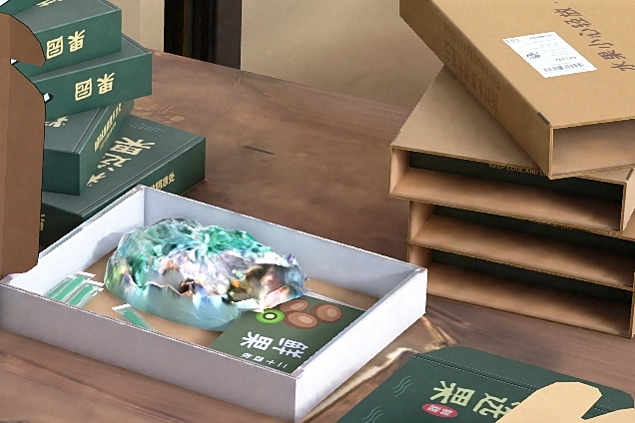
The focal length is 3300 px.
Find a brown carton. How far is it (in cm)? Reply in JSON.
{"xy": [447, 122], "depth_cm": 437.0}
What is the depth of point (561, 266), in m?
4.33
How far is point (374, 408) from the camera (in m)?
4.03
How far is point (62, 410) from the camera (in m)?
4.16
